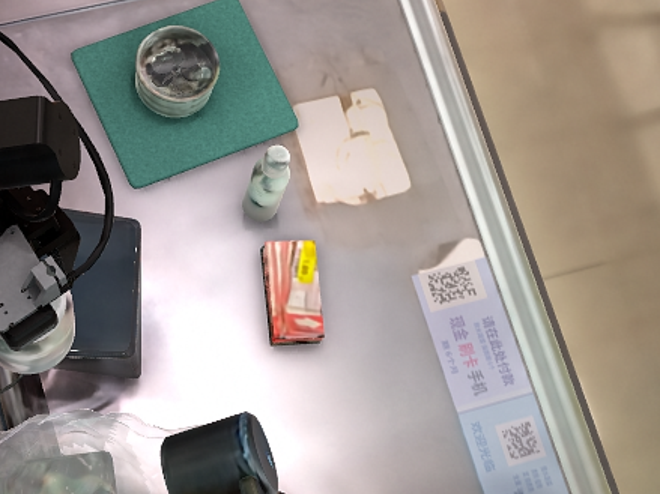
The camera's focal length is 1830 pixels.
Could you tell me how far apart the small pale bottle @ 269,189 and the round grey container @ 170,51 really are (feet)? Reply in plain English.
Somewhere around 0.6 feet.
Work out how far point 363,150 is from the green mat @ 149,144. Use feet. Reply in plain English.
~0.7 feet
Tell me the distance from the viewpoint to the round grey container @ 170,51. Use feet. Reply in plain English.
Around 5.9 feet.
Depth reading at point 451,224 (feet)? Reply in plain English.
Point 451,224 sits about 6.0 feet away.
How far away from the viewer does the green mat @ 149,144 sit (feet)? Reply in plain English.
Close to 5.9 feet.
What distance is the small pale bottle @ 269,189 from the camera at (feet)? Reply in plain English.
5.7 feet from the camera.
